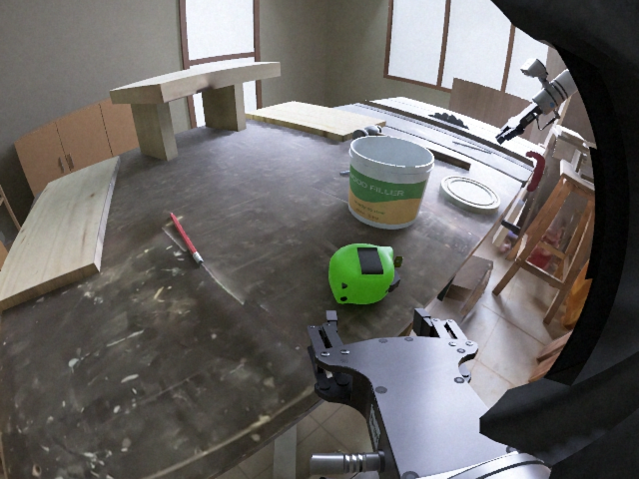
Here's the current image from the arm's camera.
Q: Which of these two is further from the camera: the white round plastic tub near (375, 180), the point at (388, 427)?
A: The white round plastic tub near (375, 180)
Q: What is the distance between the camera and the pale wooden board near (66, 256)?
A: Approx. 0.270 meters
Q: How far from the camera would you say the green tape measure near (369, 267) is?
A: Approx. 0.249 meters
